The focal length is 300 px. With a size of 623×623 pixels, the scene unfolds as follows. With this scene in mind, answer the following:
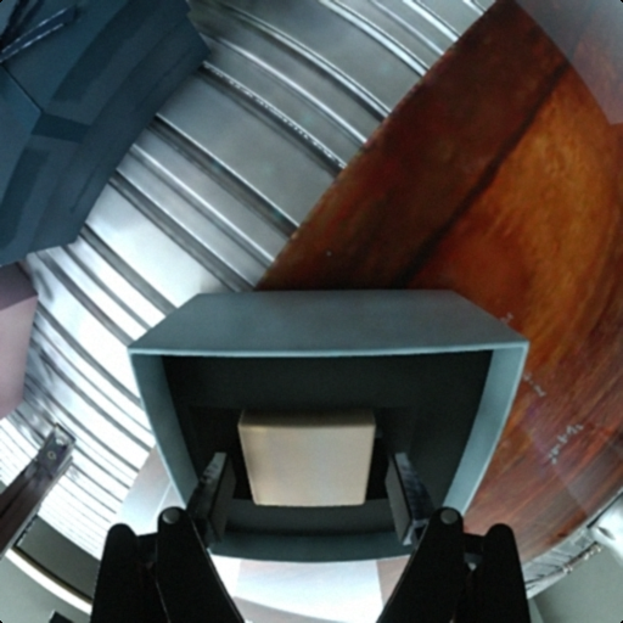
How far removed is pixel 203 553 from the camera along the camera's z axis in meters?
0.067

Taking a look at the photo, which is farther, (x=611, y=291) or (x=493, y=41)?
(x=611, y=291)

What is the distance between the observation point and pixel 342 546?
0.144 m

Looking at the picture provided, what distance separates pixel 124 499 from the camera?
0.229 metres

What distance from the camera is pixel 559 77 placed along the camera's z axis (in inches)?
4.35

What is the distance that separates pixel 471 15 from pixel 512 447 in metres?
0.325

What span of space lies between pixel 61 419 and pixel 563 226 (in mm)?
430

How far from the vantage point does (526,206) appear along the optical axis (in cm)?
14.2

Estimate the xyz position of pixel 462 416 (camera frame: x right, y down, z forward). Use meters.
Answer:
(0.070, 0.049, 0.122)

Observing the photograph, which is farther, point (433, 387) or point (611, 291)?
point (611, 291)

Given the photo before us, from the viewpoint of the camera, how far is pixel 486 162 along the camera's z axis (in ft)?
0.446

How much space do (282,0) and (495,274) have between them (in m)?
0.207

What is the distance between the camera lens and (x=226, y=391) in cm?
11.7

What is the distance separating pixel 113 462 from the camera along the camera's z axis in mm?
212

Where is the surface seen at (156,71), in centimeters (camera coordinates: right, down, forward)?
(-7.4, -11.5, 9.9)

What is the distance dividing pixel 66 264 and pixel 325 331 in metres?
0.183

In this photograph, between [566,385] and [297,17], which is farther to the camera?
[566,385]
